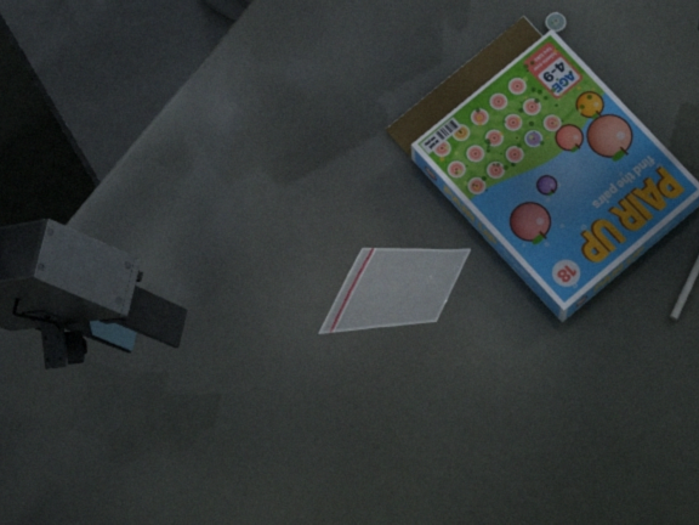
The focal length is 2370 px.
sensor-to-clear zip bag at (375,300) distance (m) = 1.89
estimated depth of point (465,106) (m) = 1.90
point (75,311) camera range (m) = 1.69
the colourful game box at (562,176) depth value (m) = 1.88
